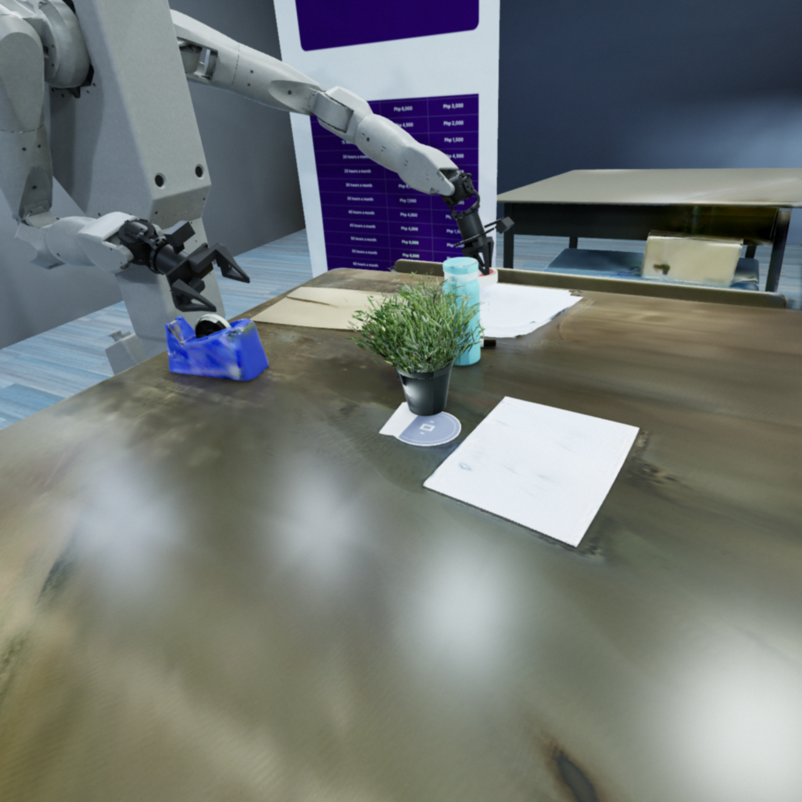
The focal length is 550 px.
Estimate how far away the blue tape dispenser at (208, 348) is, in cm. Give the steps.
Actual size ~ 19.9 cm
Opposite edges: (167, 347), (263, 350)
Apparent size = sqrt((263 - 167)**2 + (350 - 347)**2) = 96 px
Distance from the camera = focal length * actual size / apparent size = 550 * 19.9 / 96 = 114.0 cm
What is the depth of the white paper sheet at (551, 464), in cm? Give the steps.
Actual size ~ 22.3 cm
Opposite edges: (471, 432), (610, 488)
Apparent size = sqrt((610 - 471)**2 + (488 - 432)**2) = 150 px
Distance from the camera = focal length * actual size / apparent size = 550 * 22.3 / 150 = 81.8 cm
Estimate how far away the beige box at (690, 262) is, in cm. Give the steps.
Actual size ~ 18.2 cm
Opposite edges: (689, 281), (694, 233)
Apparent size = sqrt((694 - 689)**2 + (281 - 233)**2) = 48 px
Distance from the camera = focal length * actual size / apparent size = 550 * 18.2 / 48 = 208.5 cm
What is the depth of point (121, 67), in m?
1.08
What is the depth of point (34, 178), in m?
1.18
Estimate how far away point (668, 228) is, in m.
2.25
